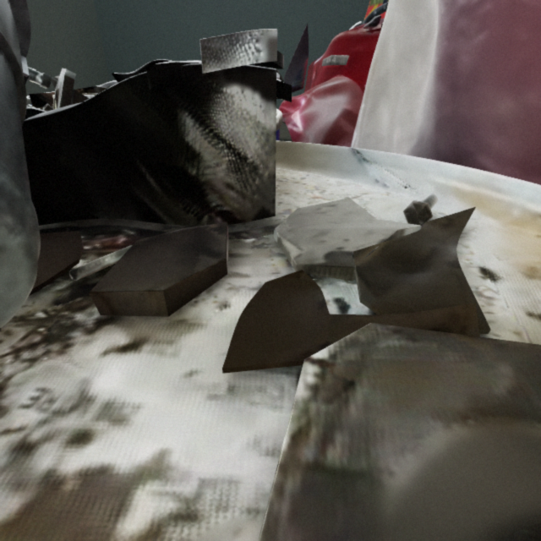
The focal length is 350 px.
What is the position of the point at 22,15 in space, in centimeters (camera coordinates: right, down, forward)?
(-12.8, -13.1, 17.8)

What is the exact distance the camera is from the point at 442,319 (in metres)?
0.107

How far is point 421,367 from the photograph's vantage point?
8.3 centimetres

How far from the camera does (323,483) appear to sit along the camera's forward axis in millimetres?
61

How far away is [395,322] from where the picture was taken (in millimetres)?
113

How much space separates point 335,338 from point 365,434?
4.3 centimetres

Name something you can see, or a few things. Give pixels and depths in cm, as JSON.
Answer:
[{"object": "light gray angular slab", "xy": [308, 235], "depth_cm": 18.1}, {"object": "black cover", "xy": [145, 125], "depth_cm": 18.3}, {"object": "dark angular block", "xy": [145, 281], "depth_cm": 13.1}]

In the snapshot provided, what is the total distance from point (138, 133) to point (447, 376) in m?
0.183

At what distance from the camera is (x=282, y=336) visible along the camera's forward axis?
0.114 meters

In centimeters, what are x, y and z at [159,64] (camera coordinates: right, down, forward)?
(-5.3, -9.8, 16.5)

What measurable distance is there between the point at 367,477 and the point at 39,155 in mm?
220

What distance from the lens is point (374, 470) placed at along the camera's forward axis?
0.207 feet

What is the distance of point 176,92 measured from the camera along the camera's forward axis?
0.172m

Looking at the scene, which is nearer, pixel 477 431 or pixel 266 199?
pixel 477 431

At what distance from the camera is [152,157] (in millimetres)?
191

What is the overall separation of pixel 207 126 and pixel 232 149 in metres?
0.017

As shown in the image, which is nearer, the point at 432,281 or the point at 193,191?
the point at 432,281

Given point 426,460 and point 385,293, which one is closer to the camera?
point 426,460
